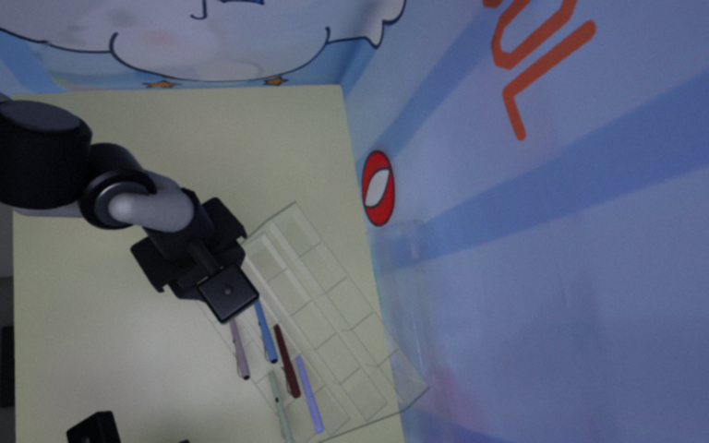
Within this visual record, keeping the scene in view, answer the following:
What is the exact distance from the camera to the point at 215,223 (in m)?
0.470

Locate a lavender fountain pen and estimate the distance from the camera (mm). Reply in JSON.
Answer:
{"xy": [318, 424], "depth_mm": 658}

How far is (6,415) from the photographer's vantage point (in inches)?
44.79

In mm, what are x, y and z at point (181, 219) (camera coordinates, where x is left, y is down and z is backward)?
(153, -2, -402)

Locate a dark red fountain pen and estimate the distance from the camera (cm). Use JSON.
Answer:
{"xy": [289, 366], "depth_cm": 68.9}

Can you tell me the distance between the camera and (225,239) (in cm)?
45.5

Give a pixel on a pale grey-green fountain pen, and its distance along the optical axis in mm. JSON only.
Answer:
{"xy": [285, 437], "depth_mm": 702}

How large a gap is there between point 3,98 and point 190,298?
0.240 metres

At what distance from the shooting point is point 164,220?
385 millimetres

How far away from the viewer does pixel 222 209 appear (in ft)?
1.582

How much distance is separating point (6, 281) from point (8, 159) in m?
1.170

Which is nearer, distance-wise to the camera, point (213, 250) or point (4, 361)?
point (213, 250)

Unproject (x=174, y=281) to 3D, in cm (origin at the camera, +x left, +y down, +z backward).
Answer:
(18.5, 6.2, -46.3)

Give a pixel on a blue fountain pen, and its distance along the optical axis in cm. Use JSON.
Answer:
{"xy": [260, 313], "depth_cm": 72.6}

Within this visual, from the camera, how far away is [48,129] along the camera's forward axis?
0.300m

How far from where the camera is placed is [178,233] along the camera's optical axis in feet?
1.362

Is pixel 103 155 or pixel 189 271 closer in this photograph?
pixel 103 155

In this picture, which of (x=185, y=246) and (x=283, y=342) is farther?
(x=283, y=342)

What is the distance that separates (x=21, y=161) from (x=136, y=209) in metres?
0.081

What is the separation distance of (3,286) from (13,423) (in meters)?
0.348

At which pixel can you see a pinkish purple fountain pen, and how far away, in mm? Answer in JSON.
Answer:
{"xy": [244, 365], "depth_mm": 712}

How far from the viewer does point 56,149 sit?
30.2 cm
